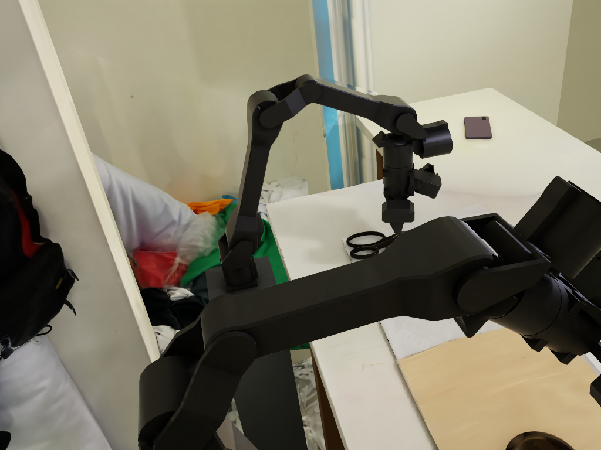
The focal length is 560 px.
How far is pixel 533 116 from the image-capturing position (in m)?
1.683

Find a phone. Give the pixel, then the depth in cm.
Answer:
(476,128), 163.7 cm

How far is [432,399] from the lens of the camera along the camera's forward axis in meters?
0.851

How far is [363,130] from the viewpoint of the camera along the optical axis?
5.933 ft

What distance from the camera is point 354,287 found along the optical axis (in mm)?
418

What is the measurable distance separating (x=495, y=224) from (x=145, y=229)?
2.091 meters

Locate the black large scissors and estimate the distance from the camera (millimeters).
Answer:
(374, 247), 1186 millimeters

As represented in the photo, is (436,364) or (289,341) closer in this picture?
(289,341)

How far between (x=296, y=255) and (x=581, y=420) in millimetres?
627

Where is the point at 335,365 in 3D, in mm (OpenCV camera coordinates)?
(58, 235, 942)

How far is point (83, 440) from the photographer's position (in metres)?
1.545

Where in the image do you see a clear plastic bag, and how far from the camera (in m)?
(205,237), 2.447 m

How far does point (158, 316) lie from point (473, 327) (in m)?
1.809

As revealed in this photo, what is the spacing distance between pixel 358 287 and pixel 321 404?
4.416 ft

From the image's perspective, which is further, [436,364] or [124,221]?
[124,221]

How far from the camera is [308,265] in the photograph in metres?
1.189

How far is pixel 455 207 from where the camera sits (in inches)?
51.53

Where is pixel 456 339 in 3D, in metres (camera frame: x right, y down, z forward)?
(0.263, 0.193, 0.947)

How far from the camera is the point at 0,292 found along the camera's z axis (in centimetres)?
117.8

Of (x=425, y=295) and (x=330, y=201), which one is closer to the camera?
(x=425, y=295)
